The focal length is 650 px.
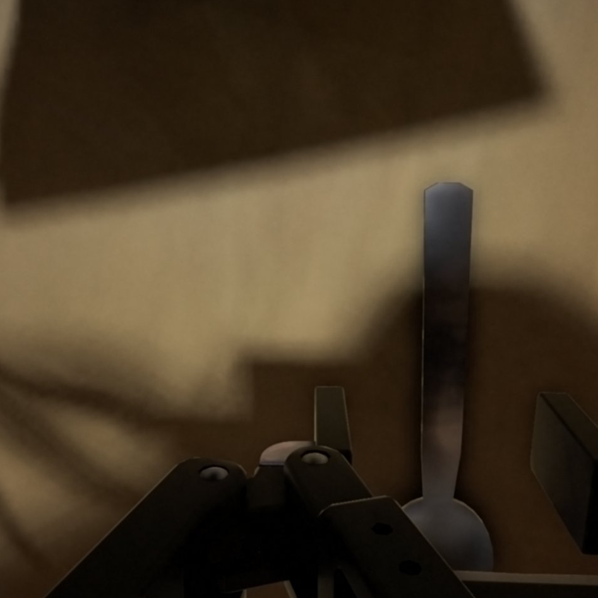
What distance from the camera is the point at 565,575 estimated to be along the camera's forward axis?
9.6cm

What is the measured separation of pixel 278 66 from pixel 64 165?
66mm

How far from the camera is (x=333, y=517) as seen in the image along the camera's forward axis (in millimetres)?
96

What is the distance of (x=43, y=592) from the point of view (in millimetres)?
217

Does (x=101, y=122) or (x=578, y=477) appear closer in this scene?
(x=578, y=477)

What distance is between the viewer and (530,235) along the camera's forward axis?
0.18 metres

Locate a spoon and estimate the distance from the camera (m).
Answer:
(451, 314), 0.182 m

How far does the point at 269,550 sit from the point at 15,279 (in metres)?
0.12

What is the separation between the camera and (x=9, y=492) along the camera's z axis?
0.686 feet

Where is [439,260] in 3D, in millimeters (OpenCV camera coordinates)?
(39, -11, 181)

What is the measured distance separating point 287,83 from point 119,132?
0.05 m

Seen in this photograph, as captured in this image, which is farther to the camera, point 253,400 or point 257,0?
point 253,400

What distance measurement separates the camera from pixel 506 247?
0.18 metres

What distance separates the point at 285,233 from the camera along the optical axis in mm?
186

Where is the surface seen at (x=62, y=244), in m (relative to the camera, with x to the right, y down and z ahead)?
(-0.069, -0.016, 0.190)

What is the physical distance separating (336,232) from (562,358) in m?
0.07

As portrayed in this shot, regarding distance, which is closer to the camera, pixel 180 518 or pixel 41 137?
pixel 180 518

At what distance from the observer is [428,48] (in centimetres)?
17.3
